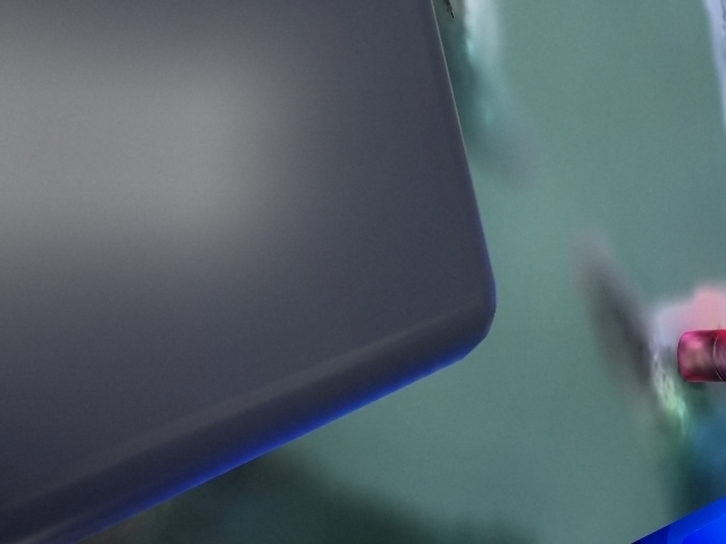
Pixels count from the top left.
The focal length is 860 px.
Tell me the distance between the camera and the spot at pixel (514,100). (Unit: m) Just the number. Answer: 0.467
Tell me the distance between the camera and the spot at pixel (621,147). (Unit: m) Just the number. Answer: 0.538
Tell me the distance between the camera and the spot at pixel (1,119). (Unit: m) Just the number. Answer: 0.089
